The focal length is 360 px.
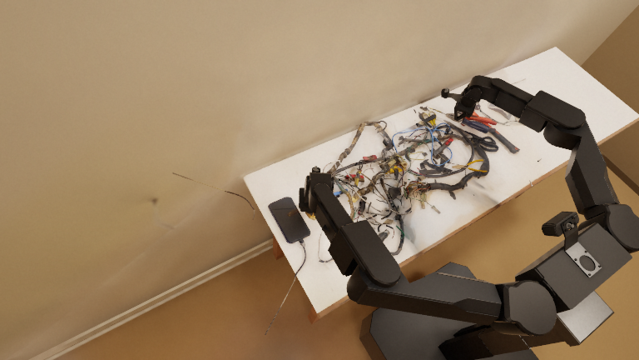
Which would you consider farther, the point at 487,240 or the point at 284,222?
the point at 487,240

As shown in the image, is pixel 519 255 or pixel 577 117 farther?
pixel 519 255

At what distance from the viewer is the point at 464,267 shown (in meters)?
1.780

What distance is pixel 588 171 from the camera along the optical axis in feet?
3.456

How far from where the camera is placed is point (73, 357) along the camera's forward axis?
5.241ft

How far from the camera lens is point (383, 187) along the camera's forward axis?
1281mm

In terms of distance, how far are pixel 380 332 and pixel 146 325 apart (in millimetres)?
1091

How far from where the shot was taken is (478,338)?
128.2 centimetres

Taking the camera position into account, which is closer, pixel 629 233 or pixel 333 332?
pixel 629 233

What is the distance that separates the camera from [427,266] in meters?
2.026

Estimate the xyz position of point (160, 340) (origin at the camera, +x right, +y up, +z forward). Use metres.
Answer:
(-0.742, -0.746, 1.674)

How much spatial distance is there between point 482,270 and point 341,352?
0.939 m

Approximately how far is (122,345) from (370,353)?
114.2 cm

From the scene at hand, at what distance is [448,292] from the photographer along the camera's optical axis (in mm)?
791

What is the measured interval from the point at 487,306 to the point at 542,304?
134 millimetres

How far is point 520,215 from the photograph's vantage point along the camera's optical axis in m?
2.279

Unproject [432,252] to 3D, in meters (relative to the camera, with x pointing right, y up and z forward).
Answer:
(0.650, -0.420, 2.072)
